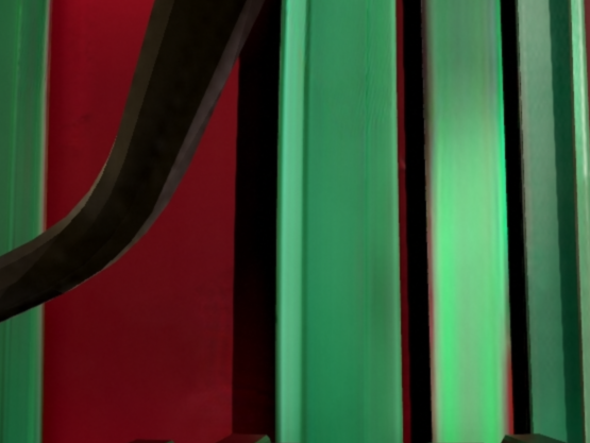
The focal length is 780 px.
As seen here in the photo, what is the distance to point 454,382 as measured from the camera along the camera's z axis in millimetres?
185

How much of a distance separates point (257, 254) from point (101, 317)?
4.3 cm

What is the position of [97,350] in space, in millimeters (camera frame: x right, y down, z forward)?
(-51, 33, 200)

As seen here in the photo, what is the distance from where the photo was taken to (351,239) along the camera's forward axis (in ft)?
0.616

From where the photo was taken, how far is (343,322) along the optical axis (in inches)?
7.30

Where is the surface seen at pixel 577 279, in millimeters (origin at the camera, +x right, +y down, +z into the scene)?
(66, 14, 179)

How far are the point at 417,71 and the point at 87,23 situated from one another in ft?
0.292

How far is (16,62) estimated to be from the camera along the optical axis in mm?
209

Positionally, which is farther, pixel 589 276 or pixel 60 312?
pixel 60 312

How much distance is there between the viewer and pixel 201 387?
19.6 cm

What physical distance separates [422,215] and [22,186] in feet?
0.341

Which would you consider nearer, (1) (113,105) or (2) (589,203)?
(2) (589,203)

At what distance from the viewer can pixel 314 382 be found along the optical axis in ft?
0.604

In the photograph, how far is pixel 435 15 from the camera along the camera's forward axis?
196mm

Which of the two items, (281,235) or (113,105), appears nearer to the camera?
(281,235)

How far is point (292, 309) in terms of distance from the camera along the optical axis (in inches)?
7.24

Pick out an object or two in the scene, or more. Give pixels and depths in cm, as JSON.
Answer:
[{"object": "light green strip", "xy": [457, 402], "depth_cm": 18.4}]
